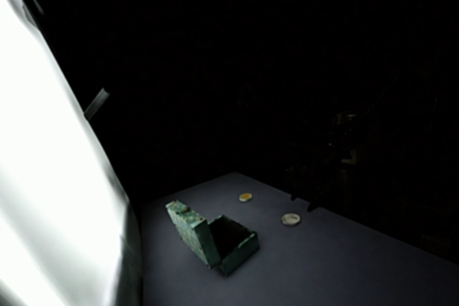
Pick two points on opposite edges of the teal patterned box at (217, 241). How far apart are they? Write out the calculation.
True span ≈ 23.5 cm
Endpoints: (170, 217), (248, 258)
Span in pixels = √((248 − 170)² + (258 − 217)²) = 88 px
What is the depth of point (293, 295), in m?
0.360
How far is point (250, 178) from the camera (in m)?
1.005
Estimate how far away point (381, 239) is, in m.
0.444
